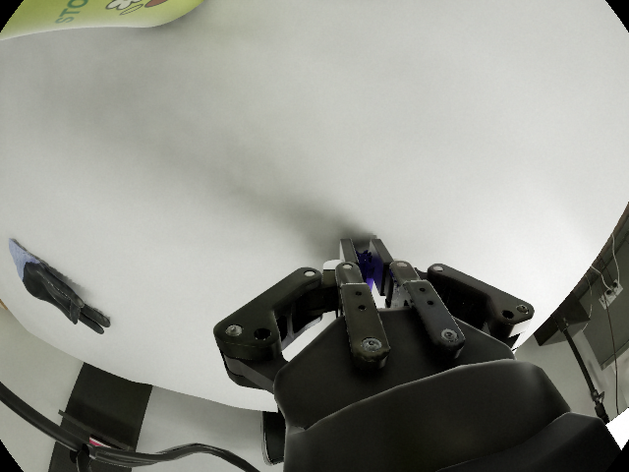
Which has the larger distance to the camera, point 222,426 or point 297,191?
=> point 222,426
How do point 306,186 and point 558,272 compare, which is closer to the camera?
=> point 306,186
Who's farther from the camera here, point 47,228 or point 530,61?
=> point 47,228
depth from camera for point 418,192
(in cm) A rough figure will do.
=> about 15 centimeters
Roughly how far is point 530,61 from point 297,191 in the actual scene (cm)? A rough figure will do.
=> about 17 centimeters
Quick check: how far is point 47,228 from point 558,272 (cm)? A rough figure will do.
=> about 55 centimeters
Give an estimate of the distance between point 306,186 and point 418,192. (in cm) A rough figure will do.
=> about 7 centimeters
